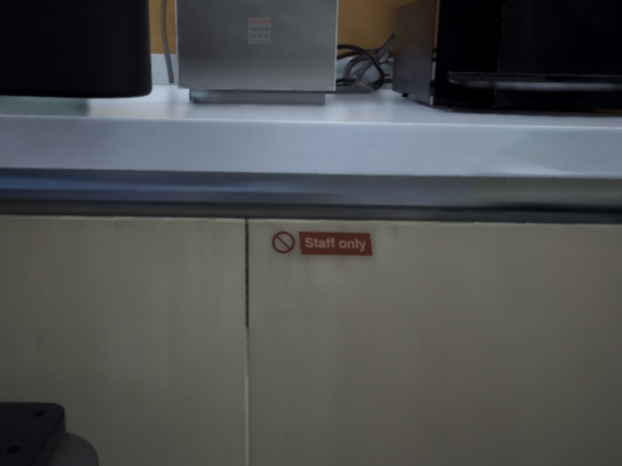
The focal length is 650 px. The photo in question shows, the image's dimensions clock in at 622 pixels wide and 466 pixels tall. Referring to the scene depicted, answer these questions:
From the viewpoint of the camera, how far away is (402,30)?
0.951 m

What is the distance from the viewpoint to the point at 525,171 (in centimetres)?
59.7

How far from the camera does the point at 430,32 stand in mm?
762

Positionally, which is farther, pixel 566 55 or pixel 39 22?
pixel 566 55

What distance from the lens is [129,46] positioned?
12.2 cm

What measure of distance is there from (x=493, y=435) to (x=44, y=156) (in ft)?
1.711

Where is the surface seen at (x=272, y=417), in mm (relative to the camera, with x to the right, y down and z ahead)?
(-39, 189, 671)

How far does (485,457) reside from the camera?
691mm

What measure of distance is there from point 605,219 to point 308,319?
31.0 centimetres

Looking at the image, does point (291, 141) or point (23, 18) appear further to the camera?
point (291, 141)

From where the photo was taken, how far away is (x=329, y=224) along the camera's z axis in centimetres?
61.9

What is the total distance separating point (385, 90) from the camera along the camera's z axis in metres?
1.144

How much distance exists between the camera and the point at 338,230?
0.621m

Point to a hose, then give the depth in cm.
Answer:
(164, 37), 109.9 cm

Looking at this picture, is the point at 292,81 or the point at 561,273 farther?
the point at 292,81

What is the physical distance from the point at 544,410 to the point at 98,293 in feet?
1.531

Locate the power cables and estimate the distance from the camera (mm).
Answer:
(364,52), 1032 mm

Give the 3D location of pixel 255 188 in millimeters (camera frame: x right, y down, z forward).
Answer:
(-53, -43, 629)

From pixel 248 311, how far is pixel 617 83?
439 mm
